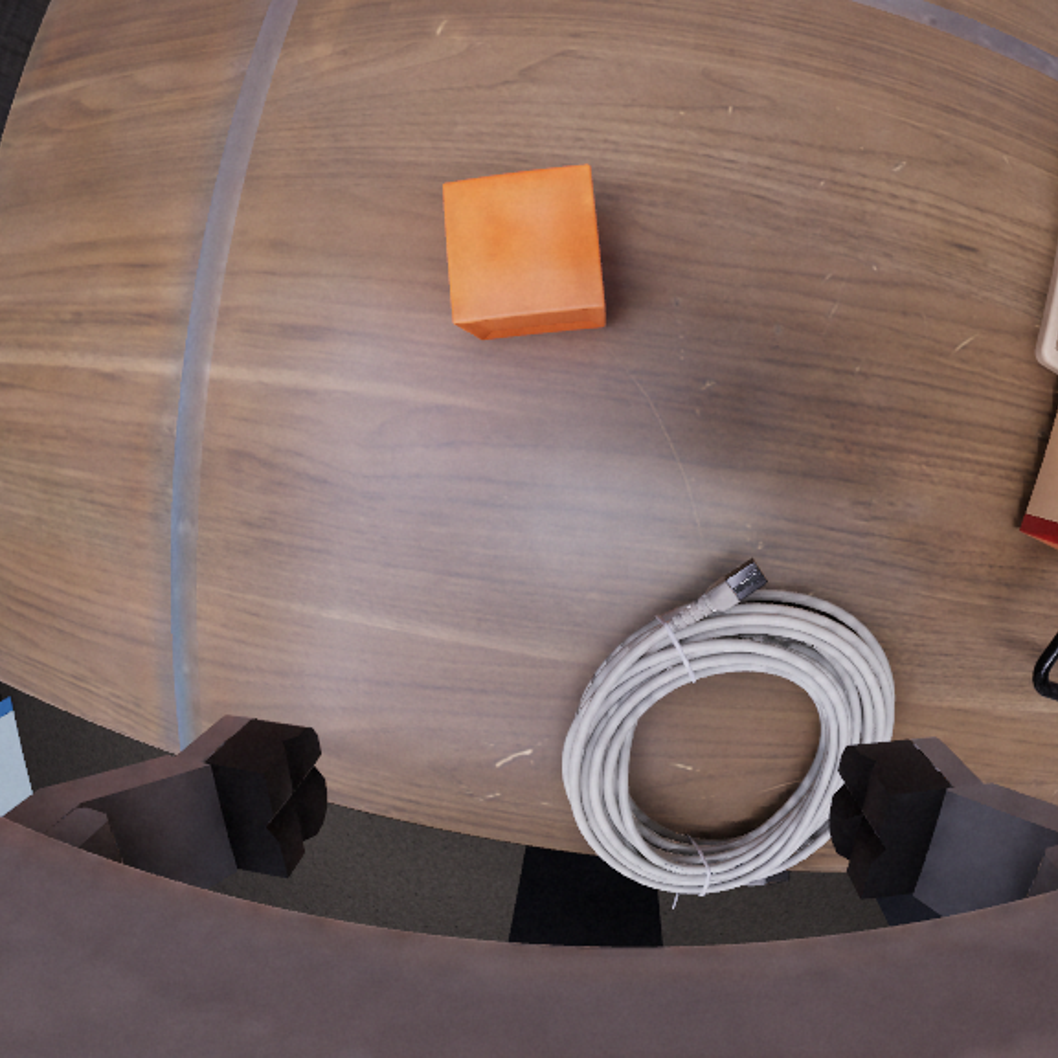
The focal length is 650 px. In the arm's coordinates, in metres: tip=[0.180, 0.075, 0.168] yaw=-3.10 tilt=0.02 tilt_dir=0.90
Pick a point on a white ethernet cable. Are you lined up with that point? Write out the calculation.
White ethernet cable: pixel (792, 649)
Going straight down, the gripper lands at: (596, 535)
Error right in the image ≈ 0.086 m
Error up in the image ≈ -0.045 m
Image right, in the arm's axes = (cos(yaw), sin(yaw)) = (cos(-3.10), sin(-3.10)) = (-0.999, -0.042)
Image up, in the arm's axes = (-sin(yaw), cos(yaw)) = (0.042, -0.999)
Move = error right × image right + error up × image up = 0.086 × (-0.999, -0.042) + (-0.045) × (0.042, -0.999) = (-0.088, 0.041) m
Goal = tip + move = (0.180, 0.075) + (-0.088, 0.041) = (0.092, 0.116) m
Length of the move = √((-0.088)² + 0.041²) = 0.097 m
Lined up (within 0.02 m)? 0.097 ≥ 0.02, so no
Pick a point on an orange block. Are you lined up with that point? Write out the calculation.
Orange block: pixel (515, 269)
Going straight down, the gripper lands at: (596, 535)
Error right in the image ≈ -0.030 m
Error up in the image ≈ 0.103 m
Image right, in the arm's axes = (cos(yaw), sin(yaw)) = (cos(-3.10), sin(-3.10)) = (-0.999, -0.042)
Image up, in the arm's axes = (-sin(yaw), cos(yaw)) = (0.042, -0.999)
Move = error right × image right + error up × image up = -0.030 × (-0.999, -0.042) + 0.103 × (0.042, -0.999) = (0.034, -0.102) m
Goal = tip + move = (0.180, 0.075) + (0.034, -0.102) = (0.214, -0.027) m
Length of the move = √(0.034² + (-0.102)²) = 0.108 m
Lined up (within 0.02 m)? 0.108 ≥ 0.02, so no
